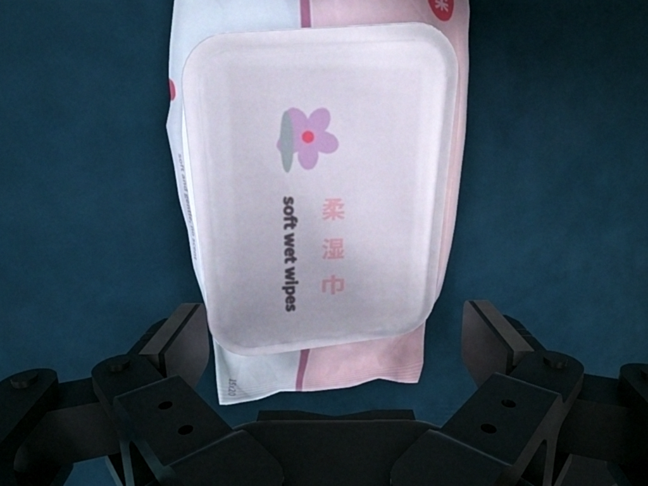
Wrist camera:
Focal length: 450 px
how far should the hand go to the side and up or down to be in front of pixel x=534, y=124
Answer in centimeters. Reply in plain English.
Translate 8.4 centimeters right and 6.6 centimeters up.
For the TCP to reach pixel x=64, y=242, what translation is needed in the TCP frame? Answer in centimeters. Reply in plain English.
It needs 10.1 centimeters left, 2.3 centimeters up and 1.8 centimeters forward.
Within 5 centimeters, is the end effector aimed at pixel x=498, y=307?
no
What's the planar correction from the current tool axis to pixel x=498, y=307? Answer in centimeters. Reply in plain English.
The alignment correction needed for pixel x=498, y=307 in the gripper's own frame is 7.8 centimeters right and 1.8 centimeters down.
